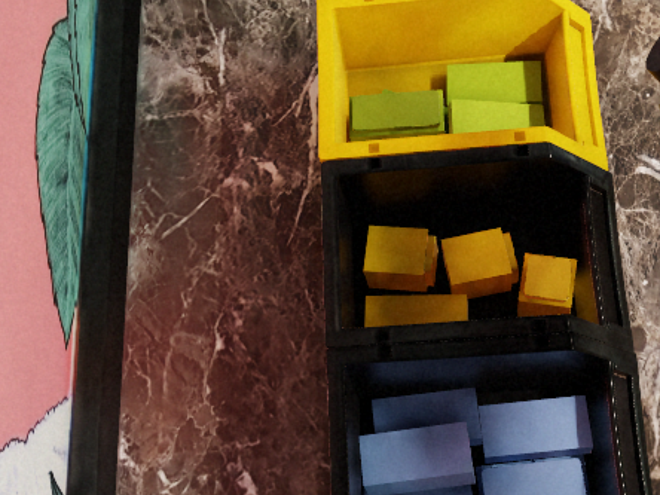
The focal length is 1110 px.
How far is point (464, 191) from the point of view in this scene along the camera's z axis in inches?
27.64

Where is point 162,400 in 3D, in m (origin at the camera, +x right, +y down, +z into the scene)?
(-0.109, 0.100, 0.724)

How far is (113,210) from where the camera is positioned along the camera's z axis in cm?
80.3

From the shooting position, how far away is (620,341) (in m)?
0.655

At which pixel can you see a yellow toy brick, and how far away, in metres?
(403, 251), 0.701 metres

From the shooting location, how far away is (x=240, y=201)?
0.770m

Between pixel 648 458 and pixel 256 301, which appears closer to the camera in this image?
pixel 648 458

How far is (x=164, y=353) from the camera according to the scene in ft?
2.414

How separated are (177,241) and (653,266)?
31.7cm

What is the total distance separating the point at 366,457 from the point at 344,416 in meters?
0.037

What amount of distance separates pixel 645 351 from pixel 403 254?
0.162 metres

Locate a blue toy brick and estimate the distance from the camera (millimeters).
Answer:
(451, 452), 635 millimeters

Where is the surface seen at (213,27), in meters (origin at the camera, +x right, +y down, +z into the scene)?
(-0.087, -0.163, 0.827)

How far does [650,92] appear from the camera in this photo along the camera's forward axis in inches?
29.79

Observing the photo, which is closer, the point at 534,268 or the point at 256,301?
the point at 534,268

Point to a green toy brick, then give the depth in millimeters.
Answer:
(523, 89), 751 millimeters

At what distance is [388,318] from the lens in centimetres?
69.4

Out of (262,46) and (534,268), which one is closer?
(534,268)

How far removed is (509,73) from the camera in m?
0.757

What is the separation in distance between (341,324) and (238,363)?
112mm
